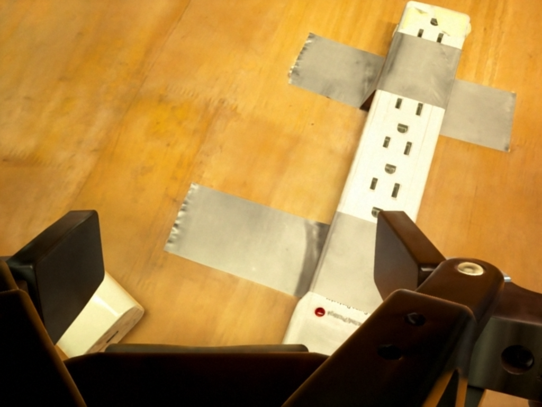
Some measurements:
Based on this photo, what's the distance between the white power strip located at (376,171) and the spot at pixel (288,179)? Report lengths in cm. Answer in JSON.
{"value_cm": 5.8}
Camera distance of the spot at pixel (207,96)? Report lengths in cm. Answer in JSON.
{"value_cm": 32.8}
Estimate the camera's range to the spot at pixel (327,256). Report lengths in cm. Answer in JSON.
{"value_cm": 25.5}
How far does the spot at pixel (533,240) lie from the point of view of this shot? Report lengths in cm. Answer in JSON.
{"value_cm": 28.3}
